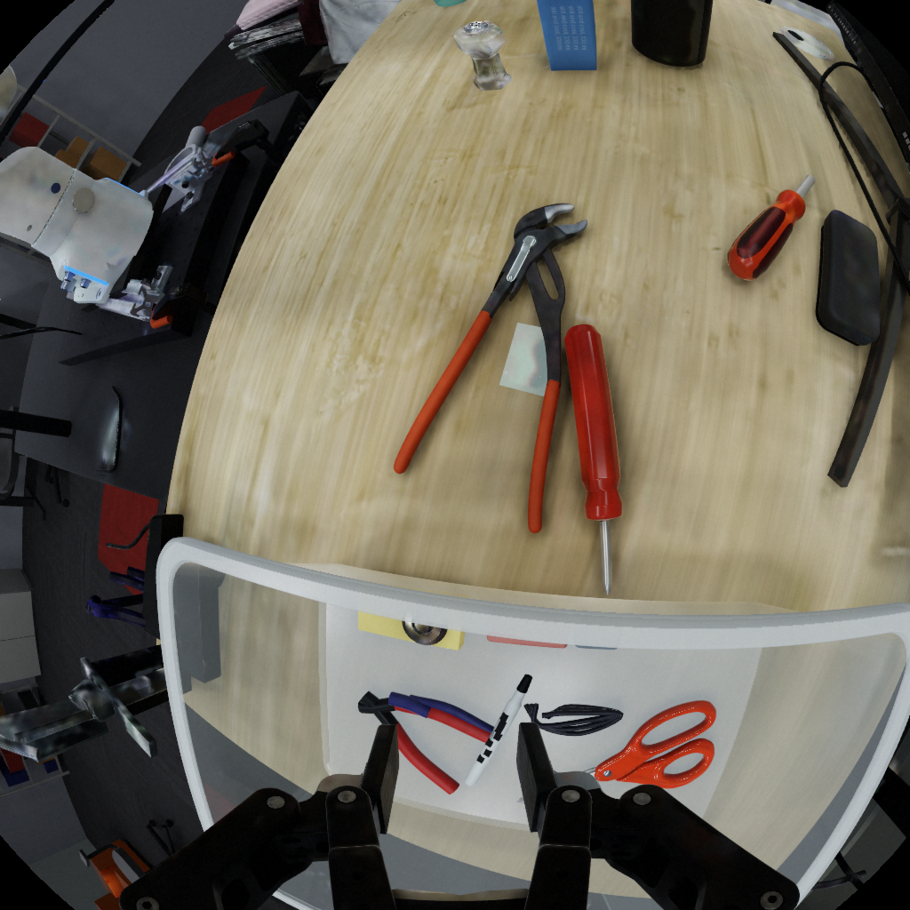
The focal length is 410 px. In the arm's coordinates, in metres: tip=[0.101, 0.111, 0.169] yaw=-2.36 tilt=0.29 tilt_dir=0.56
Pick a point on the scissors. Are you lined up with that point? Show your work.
Scissors: pixel (632, 771)
Going straight down, the gripper lands at: (510, 633)
Gap right in the image: about 0.094 m
Gap up in the image: about -0.118 m
Image right, in the arm's axes = (cos(yaw), sin(yaw)) = (cos(-2.36), sin(-2.36)) = (-0.710, -0.704)
Image up, in the arm's axes = (-sin(yaw), cos(yaw)) = (0.704, -0.710)
Move = gap right * image right + gap up * image up = 0.094 * (-0.710, -0.704) + (-0.118) * (0.704, -0.710) = (-0.150, 0.018) m
Goal = tip + move = (0.101, 0.111) + (-0.150, 0.018) = (-0.049, 0.129) m
Distance to move = sqrt((-0.150)^2 + 0.018^2) = 0.151 m
Lined up (within 0.02 m)? 0.151 >= 0.02, so no
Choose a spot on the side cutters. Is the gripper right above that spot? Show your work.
Side cutters: pixel (405, 744)
Going straight down, the gripper lands at: (510, 633)
Gap right in the image: about -0.077 m
Gap up in the image: about -0.106 m
Image right, in the arm's axes = (cos(yaw), sin(yaw)) = (cos(-2.36), sin(-2.36)) = (-0.710, -0.704)
Image up, in the arm's axes = (-sin(yaw), cos(yaw)) = (0.704, -0.710)
Move = gap right * image right + gap up * image up = -0.077 * (-0.710, -0.704) + (-0.106) * (0.704, -0.710) = (-0.020, 0.129) m
Goal = tip + move = (0.101, 0.111) + (-0.020, 0.129) = (0.081, 0.240) m
Distance to move = sqrt((-0.020)^2 + 0.129^2) = 0.131 m
Lined up (within 0.02 m)? 0.131 >= 0.02, so no
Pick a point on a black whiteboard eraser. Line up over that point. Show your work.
Black whiteboard eraser: pixel (841, 242)
Going straight down, the gripper lands at: (510, 633)
Gap right in the image: about 0.280 m
Gap up in the image: about 0.276 m
Image right, in the arm's axes = (cos(yaw), sin(yaw)) = (cos(-2.36), sin(-2.36)) = (-0.710, -0.704)
Image up, in the arm's axes = (-sin(yaw), cos(yaw)) = (0.704, -0.710)
Move = gap right * image right + gap up * image up = 0.280 * (-0.710, -0.704) + 0.276 * (0.704, -0.710) = (-0.004, -0.393) m
Goal = tip + move = (0.101, 0.111) + (-0.004, -0.393) = (0.097, -0.282) m
Distance to move = sqrt((-0.004)^2 + (-0.393)^2) = 0.393 m
Lined up already (within 0.02 m)? 0.393 >= 0.02, so no
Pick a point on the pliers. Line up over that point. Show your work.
Pliers: pixel (542, 243)
Going straight down, the gripper lands at: (510, 633)
Gap right in the image: about 0.027 m
Gap up in the image: about 0.268 m
Image right, in the arm's axes = (cos(yaw), sin(yaw)) = (cos(-2.36), sin(-2.36)) = (-0.710, -0.704)
Image up, in the arm's axes = (-sin(yaw), cos(yaw)) = (0.704, -0.710)
Move = gap right * image right + gap up * image up = 0.027 * (-0.710, -0.704) + 0.268 * (0.704, -0.710) = (0.170, -0.209) m
Goal = tip + move = (0.101, 0.111) + (0.170, -0.209) = (0.271, -0.098) m
Distance to move = sqrt(0.170^2 + (-0.209)^2) = 0.269 m
Lined up already (within 0.02 m)? 0.269 >= 0.02, so no
